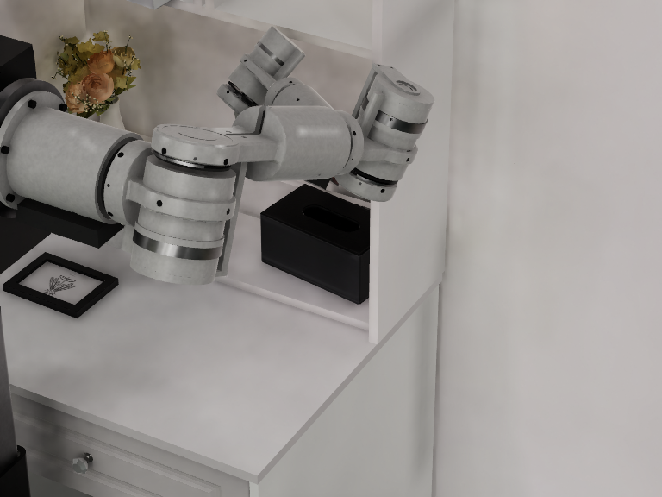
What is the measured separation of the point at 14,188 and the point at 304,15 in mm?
691

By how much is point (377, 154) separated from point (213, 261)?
1.050 ft

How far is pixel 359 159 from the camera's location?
2.48 m

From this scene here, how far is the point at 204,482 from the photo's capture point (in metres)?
2.92

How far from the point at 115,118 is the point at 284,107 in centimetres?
97.4

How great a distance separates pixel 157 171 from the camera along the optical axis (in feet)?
7.43

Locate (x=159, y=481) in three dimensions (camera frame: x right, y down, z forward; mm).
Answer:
(-260, 353, 2961)

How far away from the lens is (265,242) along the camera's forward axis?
10.609ft

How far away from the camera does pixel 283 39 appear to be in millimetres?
2790

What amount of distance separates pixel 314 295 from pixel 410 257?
17.9 centimetres

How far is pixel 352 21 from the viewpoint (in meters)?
2.89

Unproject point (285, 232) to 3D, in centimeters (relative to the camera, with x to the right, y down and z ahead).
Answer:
(-7.4, -2.6, 319.0)

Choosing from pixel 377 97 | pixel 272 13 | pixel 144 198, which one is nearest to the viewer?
pixel 144 198

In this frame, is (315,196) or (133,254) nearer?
(133,254)

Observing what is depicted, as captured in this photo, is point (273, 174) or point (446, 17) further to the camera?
point (446, 17)

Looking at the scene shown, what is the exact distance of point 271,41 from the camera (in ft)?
9.17

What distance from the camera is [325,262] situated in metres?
3.16
